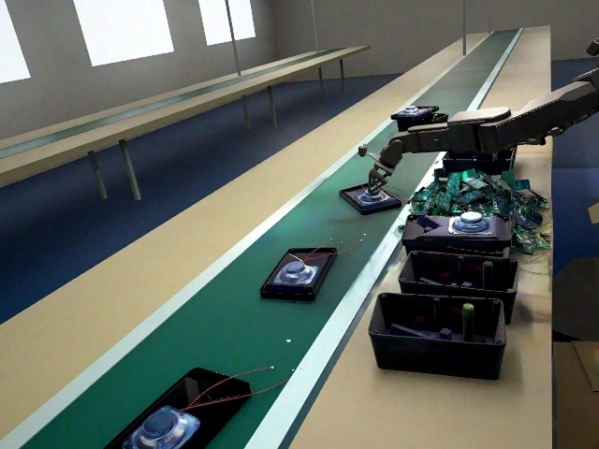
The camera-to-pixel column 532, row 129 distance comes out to 132.1 cm.
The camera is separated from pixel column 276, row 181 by 206.4 cm.
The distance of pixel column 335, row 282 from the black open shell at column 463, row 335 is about 37.3 cm.
